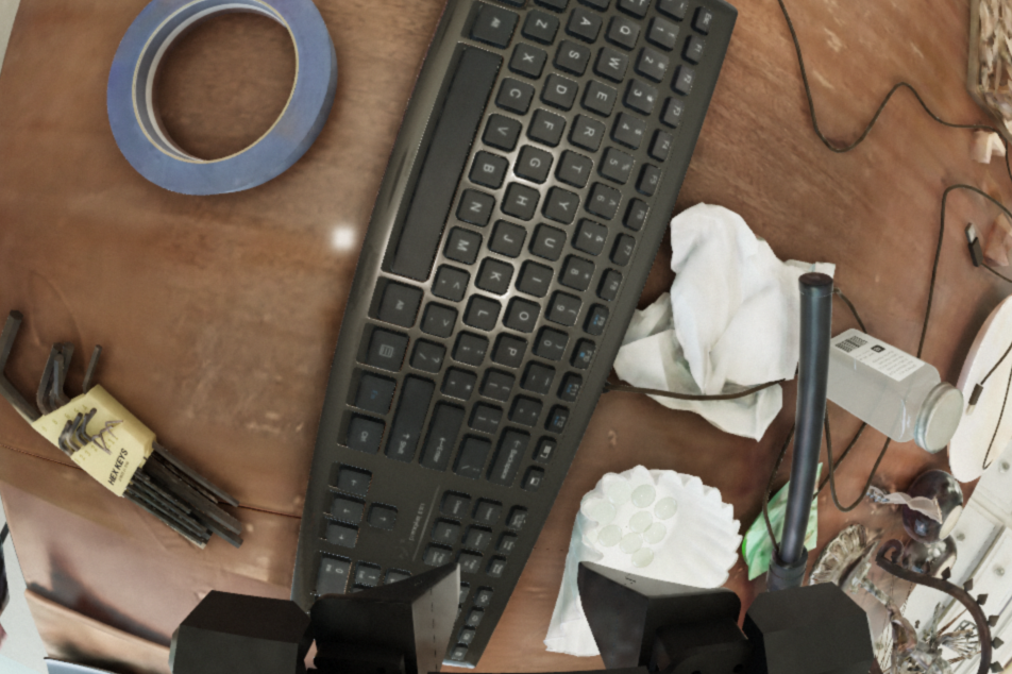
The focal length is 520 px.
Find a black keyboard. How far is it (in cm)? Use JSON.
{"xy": [600, 83], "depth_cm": 21.2}
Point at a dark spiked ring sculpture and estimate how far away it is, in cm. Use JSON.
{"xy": [833, 559], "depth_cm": 41.3}
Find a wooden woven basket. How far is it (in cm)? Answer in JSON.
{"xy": [1009, 99], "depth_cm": 23.1}
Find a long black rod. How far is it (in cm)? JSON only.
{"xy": [819, 306], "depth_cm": 23.8}
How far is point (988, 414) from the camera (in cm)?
41.1
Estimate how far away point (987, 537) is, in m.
1.028
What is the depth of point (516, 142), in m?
0.224
